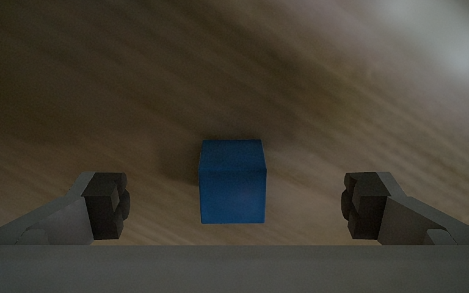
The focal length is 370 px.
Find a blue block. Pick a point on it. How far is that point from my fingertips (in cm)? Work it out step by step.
Where the fingertips would meet: pixel (235, 186), depth ≈ 13.7 cm
Blue block: pixel (219, 170), depth ≈ 13.8 cm
Ahead = object depth - fingertip depth = 13.8 - 13.7 = 0.1 cm
Right of the fingertips ≈ -0.6 cm
Down from the fingertips ≈ -0.6 cm
Total distance = √(ahead² + right² + down²) = √(0.1² + (-0.6)² + (-0.6)²) = 0.9 cm
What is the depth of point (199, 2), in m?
0.136
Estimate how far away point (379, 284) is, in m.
0.074
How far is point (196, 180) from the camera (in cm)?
17.1
